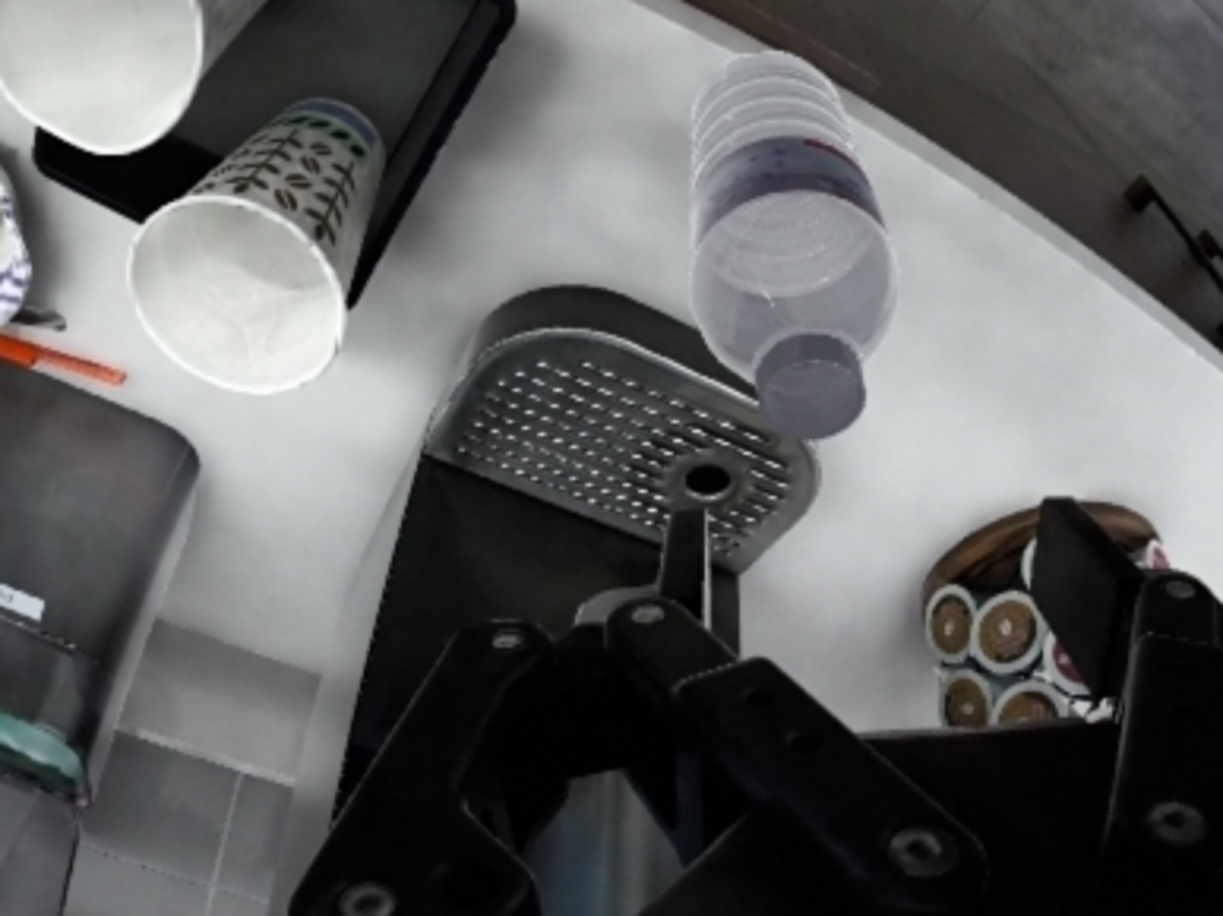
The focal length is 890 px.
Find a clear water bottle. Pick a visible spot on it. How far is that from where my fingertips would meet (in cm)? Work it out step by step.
Where the fingertips would meet: at (869, 534), depth ~ 17.0 cm
Clear water bottle: at (804, 219), depth ~ 23.5 cm
Forward = object depth - fingertip depth = 23.5 - 17.0 = 6.5 cm
Right of the fingertips ~ -0.3 cm
Down from the fingertips ~ -8.3 cm
Total distance = sqrt(forward**2 + right**2 + down**2) = sqrt(6.5**2 + (-0.3)**2 + (-8.3)**2) = 10.5 cm
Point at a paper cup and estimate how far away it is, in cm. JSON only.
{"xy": [292, 247], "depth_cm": 36.7}
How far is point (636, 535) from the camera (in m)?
0.509
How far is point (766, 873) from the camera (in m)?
0.078
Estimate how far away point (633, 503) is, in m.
0.488
